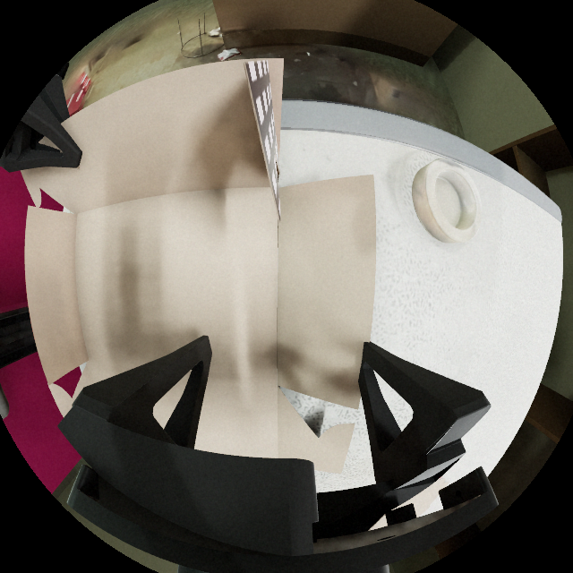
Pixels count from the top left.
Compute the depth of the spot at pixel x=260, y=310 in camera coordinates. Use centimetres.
About 13.3 centimetres.

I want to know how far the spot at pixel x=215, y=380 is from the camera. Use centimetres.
13.7 centimetres, roughly.

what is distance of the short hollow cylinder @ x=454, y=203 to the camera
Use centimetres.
Maybe 12.6 centimetres.

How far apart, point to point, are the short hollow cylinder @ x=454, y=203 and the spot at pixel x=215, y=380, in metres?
0.227 metres or so.

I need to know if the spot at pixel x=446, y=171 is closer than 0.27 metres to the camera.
yes

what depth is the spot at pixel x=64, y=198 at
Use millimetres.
Close to 101 millimetres.

